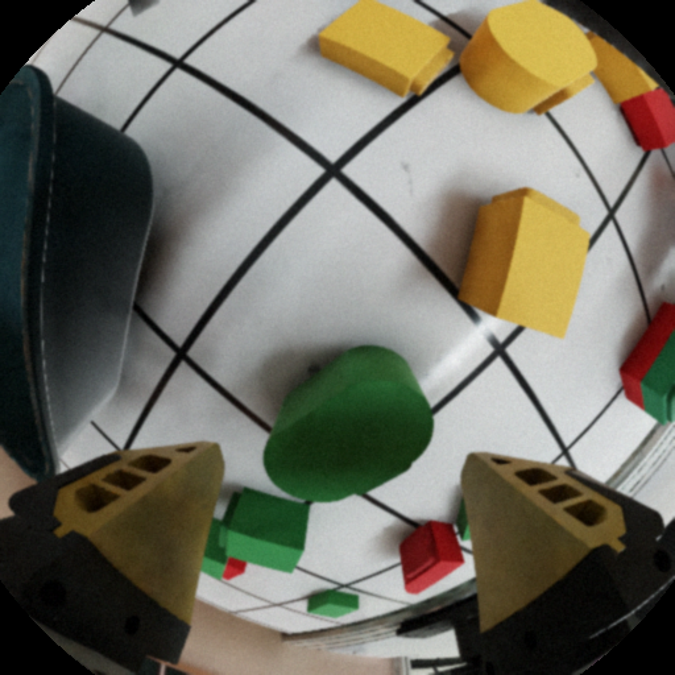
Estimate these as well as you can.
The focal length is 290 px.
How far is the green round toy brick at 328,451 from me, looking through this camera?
9.0 centimetres

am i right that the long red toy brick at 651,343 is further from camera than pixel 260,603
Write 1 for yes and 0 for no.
0

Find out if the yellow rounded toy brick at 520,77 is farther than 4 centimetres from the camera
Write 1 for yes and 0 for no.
1

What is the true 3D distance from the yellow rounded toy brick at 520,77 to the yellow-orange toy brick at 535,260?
6.8 centimetres

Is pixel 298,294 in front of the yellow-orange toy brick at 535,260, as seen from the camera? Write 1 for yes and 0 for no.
0

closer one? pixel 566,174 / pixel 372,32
pixel 372,32

